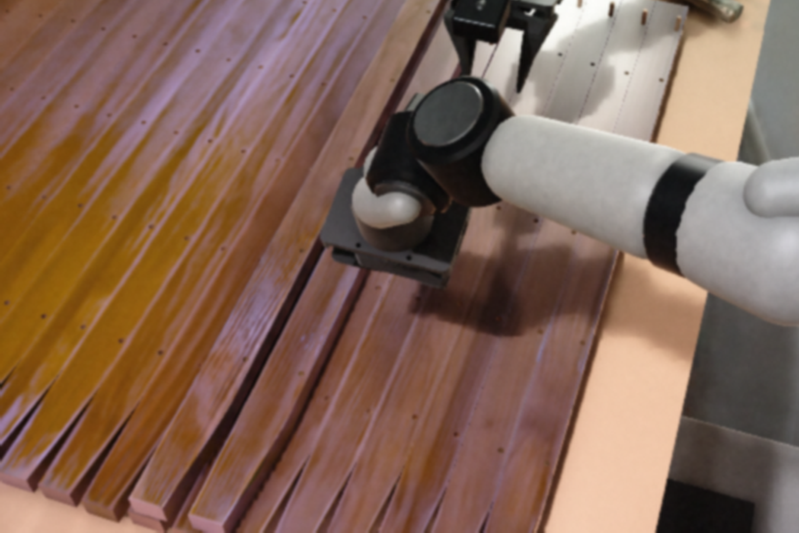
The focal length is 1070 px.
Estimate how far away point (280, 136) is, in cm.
113.5
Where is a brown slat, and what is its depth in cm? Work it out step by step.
Location: (499, 264)
Edge pixels: (442, 367), (484, 383)
Span in the image = sqrt((484 - 442)**2 + (383 - 367)**2) = 45 px
True span ~ 4.0 cm
Distance from the camera = focal length * true span / span in the image = 1070 * 4.0 / 45 = 95.1 cm
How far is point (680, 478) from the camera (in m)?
1.654
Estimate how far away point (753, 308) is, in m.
0.513
